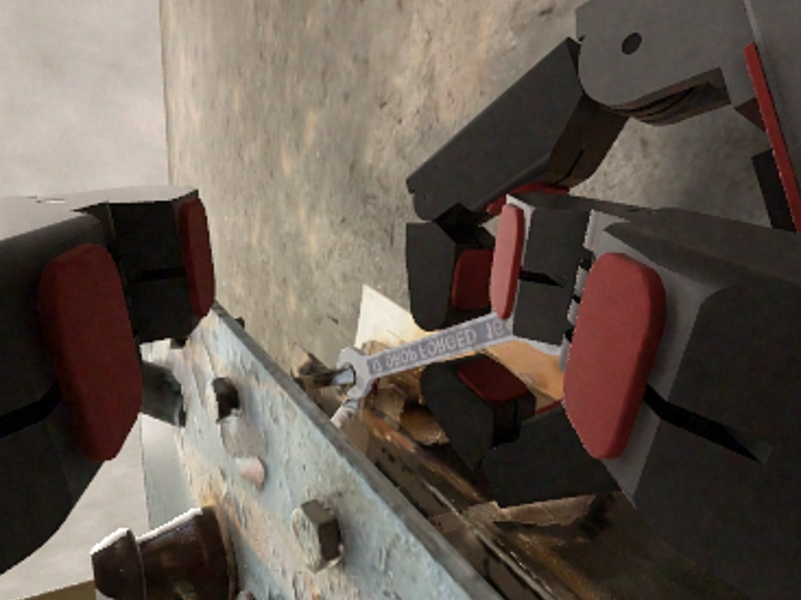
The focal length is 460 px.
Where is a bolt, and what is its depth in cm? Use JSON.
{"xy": [308, 531], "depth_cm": 11.5}
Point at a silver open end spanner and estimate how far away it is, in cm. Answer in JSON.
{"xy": [365, 376], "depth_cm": 28.4}
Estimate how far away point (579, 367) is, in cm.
9.0
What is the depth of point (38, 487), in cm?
6.4
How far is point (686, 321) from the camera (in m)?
0.061
